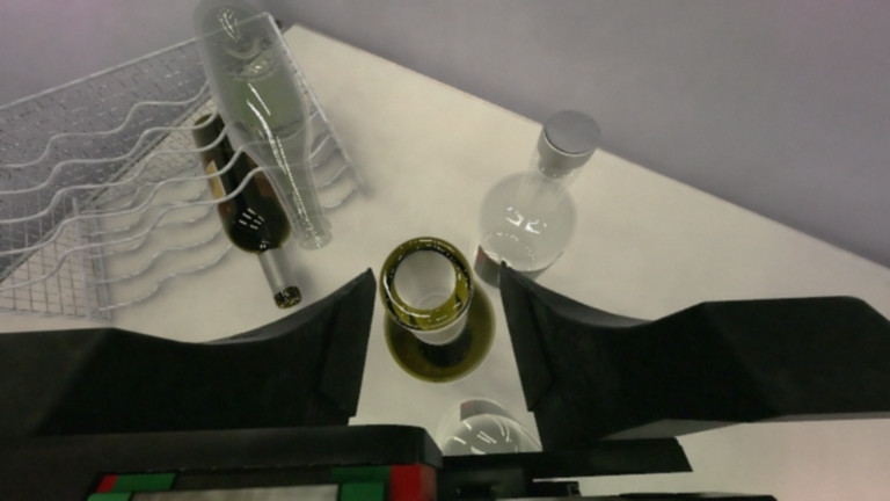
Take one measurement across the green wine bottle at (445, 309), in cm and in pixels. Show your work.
Actual size ≈ 6.7 cm
Edge pixels: (383, 315), (493, 305)
Size in pixels = sqrt((493 - 383)^2 + (315 - 305)^2) = 110 px
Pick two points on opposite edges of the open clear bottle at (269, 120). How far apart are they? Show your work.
Actual size ≈ 7.6 cm
Edge pixels: (233, 136), (306, 104)
Size in pixels = sqrt((306 - 233)^2 + (136 - 104)^2) = 80 px
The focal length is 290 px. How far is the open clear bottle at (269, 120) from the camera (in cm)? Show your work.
Distance = focal length * actual size / size in pixels = 290 * 7.6 / 80 = 27.6 cm
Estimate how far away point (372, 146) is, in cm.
46.3
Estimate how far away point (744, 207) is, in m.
0.423
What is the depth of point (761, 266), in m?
0.381
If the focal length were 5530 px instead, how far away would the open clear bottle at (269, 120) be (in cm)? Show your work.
Distance = focal length * actual size / size in pixels = 5530 * 7.6 / 80 = 525.4 cm
